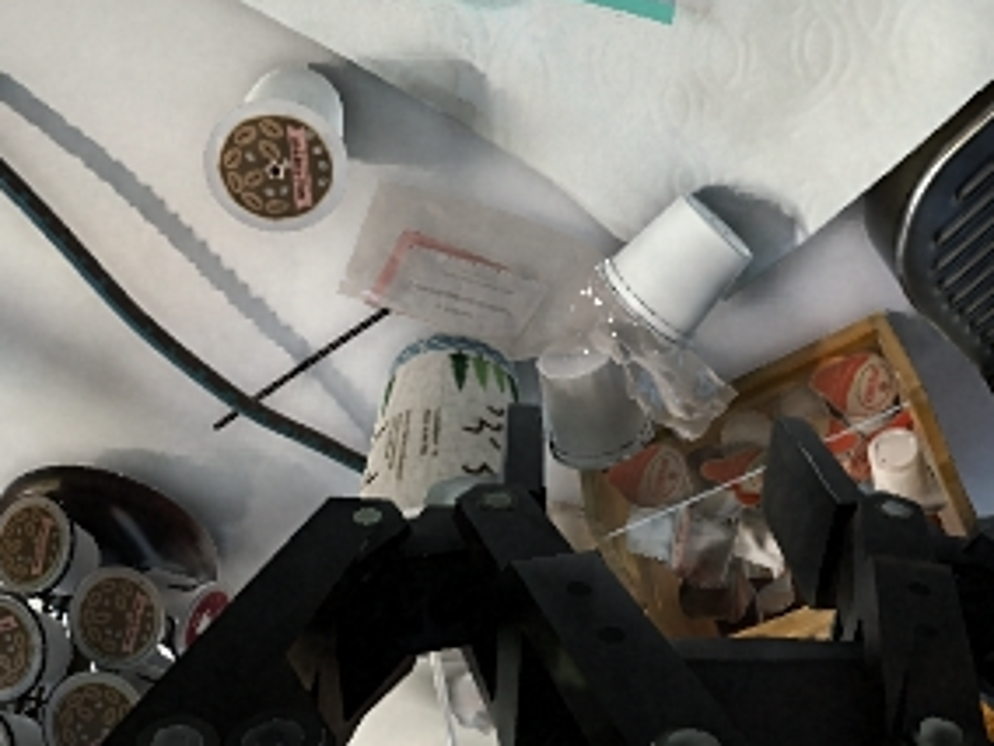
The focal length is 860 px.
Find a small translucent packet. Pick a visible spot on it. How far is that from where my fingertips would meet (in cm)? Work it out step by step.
Where the fingertips would meet: at (650, 452), depth ≈ 17.2 cm
Small translucent packet: at (407, 257), depth ≈ 33.9 cm
Forward = object depth − fingertip depth = 33.9 − 17.2 = 16.7 cm
Right of the fingertips ≈ -7.3 cm
Down from the fingertips ≈ -7.5 cm
Distance = √(forward² + right² + down²) = √(16.7² + (-7.3)² + (-7.5)²) = 19.7 cm
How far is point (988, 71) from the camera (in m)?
0.258
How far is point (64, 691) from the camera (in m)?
0.332
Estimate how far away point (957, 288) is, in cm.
31.8
